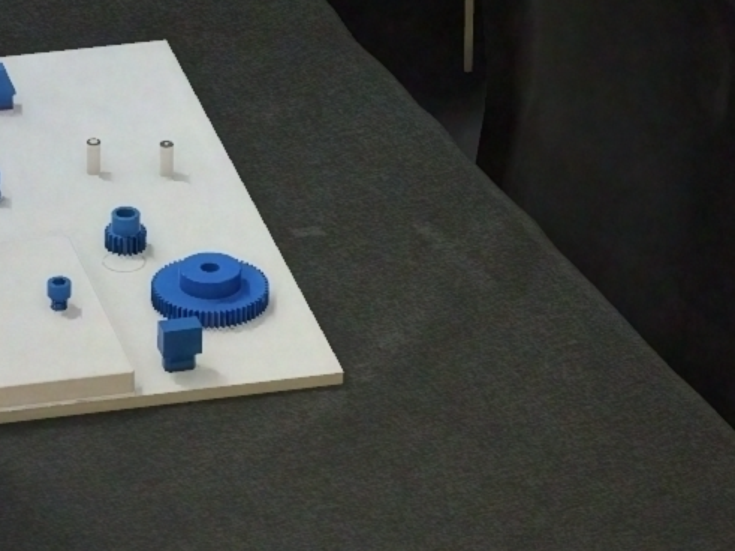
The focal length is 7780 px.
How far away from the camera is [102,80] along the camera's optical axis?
4.33m

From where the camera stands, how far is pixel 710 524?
3.94m

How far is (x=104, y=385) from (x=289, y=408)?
9.7 cm

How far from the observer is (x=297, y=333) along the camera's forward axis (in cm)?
408.9

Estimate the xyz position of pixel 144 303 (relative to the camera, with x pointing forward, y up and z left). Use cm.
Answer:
(411.3, -1.5, 11.8)

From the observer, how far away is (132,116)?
429.6 centimetres

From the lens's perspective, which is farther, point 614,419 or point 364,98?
point 364,98

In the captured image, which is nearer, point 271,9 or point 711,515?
point 711,515

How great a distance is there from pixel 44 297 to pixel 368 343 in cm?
17.3

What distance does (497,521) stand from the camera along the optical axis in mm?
3940

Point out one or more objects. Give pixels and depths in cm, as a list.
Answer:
- large blue gear [223,300]: 409.8 cm

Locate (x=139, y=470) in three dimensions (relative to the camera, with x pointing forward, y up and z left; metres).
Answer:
(3.976, -0.100, 0.116)

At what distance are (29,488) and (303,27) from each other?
52.2 cm

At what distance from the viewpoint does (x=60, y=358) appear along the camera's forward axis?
4032 millimetres

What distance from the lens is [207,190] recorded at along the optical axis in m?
4.22

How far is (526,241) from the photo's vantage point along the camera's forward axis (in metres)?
4.19

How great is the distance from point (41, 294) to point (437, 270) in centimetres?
22.2
